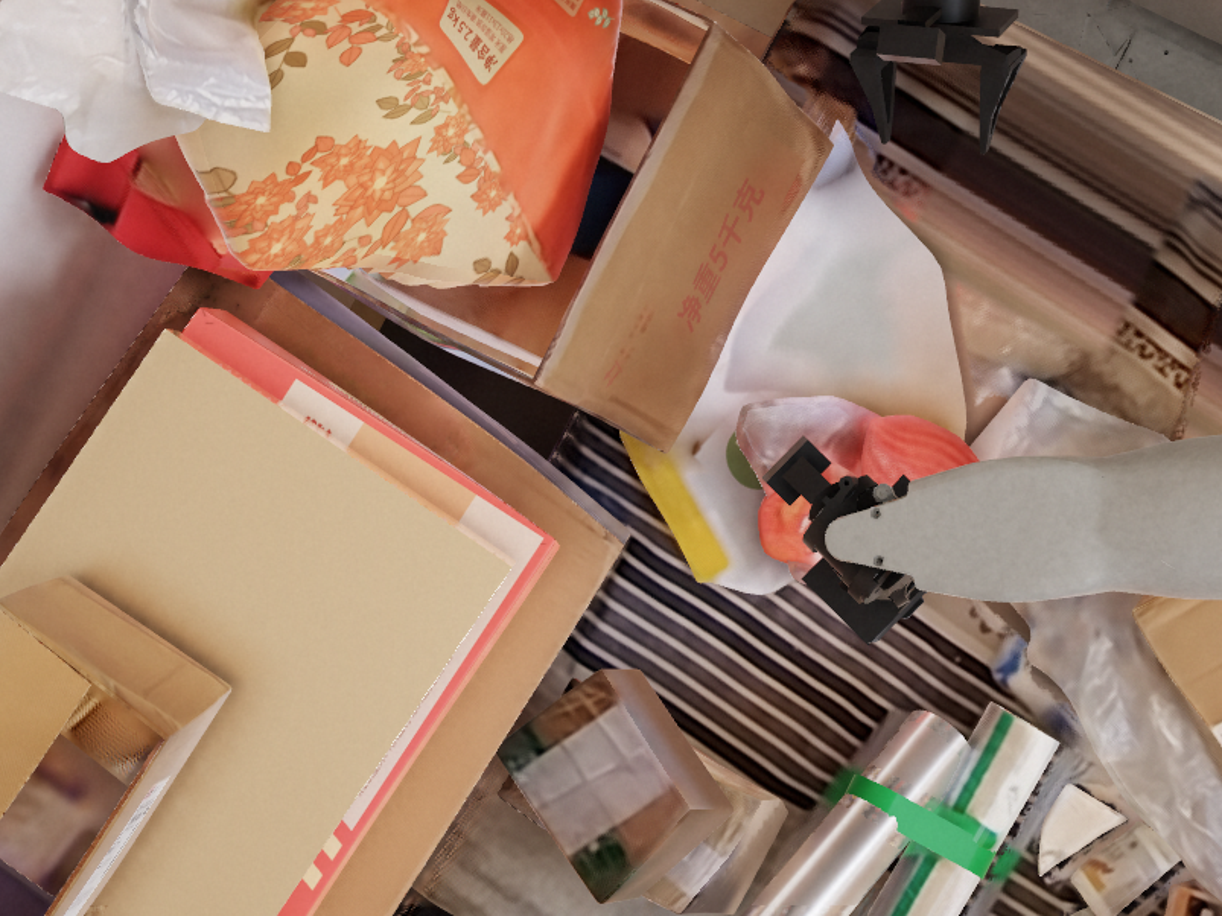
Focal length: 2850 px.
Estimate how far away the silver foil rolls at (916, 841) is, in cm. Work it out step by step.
True size ~ 12.6 cm
Endpoints: (848, 786), (974, 888)
Apparent size = sqrt((974 - 848)**2 + (888 - 786)**2) = 162 px
Distance from the camera = focal length * true size / apparent size = 2850 * 12.6 / 162 = 221.7 cm
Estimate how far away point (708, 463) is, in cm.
227.3
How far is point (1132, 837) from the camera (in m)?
2.178
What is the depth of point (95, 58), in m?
1.706
